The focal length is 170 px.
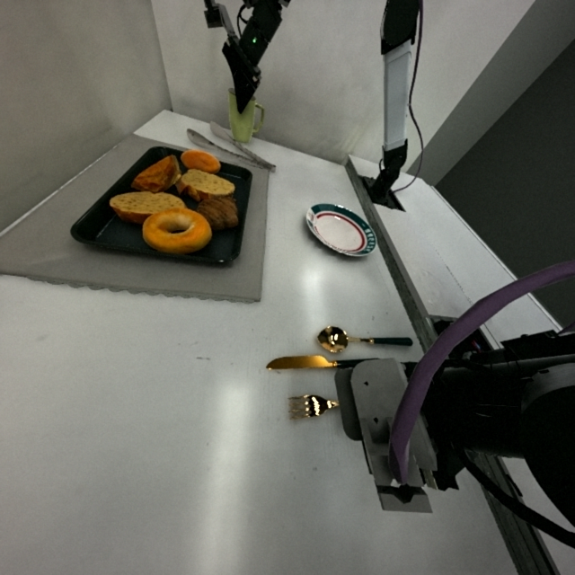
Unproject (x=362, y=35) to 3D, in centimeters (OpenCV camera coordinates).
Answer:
(23.3, -78.2, 52.9)

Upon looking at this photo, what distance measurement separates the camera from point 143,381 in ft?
0.669

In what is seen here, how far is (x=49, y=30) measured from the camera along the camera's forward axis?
0.283 meters

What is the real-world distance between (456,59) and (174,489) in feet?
4.077

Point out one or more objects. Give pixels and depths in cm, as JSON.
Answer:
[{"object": "spoon", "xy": [333, 340], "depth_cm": 29.3}, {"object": "light green mug", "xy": [241, 131], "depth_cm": 58.3}, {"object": "golden bagel", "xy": [178, 216], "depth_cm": 28.7}, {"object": "bread slice", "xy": [202, 185], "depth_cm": 37.6}, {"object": "white plate", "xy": [331, 231], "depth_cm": 45.6}, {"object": "orange bread roll", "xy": [197, 161], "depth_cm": 40.1}]

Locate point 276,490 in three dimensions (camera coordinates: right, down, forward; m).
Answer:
(-0.012, 0.219, 0.185)

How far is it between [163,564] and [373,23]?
115.2 cm

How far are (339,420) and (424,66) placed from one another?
1073 millimetres

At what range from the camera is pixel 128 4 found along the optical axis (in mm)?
411

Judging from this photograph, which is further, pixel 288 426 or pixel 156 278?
pixel 156 278

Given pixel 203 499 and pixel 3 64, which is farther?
pixel 3 64

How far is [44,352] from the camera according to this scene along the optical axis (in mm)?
195

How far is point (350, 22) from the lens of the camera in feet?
1.674

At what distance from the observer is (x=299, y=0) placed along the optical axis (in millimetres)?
481

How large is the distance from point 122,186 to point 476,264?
93.5 cm

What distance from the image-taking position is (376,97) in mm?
639

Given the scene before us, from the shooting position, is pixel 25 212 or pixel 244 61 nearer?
pixel 25 212

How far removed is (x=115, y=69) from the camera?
0.404m
